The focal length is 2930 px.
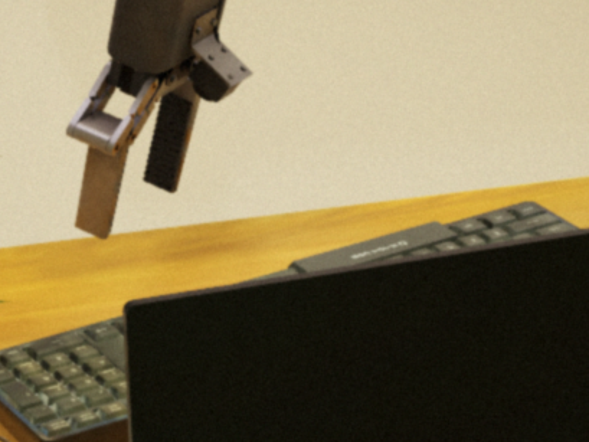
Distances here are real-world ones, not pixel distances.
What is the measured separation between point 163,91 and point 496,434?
364 mm

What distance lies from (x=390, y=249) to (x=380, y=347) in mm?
507

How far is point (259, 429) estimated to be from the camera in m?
1.41

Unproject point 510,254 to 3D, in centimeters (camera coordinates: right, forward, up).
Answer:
(10.5, 142.2, -1.6)

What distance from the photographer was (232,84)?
5.584ft

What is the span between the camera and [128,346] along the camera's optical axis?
137.3cm

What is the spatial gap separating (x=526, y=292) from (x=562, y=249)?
0.03 m

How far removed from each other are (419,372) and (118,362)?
398 millimetres

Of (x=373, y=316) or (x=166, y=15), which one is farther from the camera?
(x=166, y=15)

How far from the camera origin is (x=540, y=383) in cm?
145.5

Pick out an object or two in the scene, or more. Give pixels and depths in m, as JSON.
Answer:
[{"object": "black keyboard", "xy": [79, 409], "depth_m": 1.735}]

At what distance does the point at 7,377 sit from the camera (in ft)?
5.80

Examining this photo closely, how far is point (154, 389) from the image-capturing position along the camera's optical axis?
4.546 ft

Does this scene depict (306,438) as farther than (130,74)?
No

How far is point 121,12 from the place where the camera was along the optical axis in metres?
1.68

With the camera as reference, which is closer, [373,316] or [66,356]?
[373,316]

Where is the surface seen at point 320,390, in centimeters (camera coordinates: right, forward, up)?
(1.3, 141.6, -8.2)

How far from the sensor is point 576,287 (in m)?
1.44
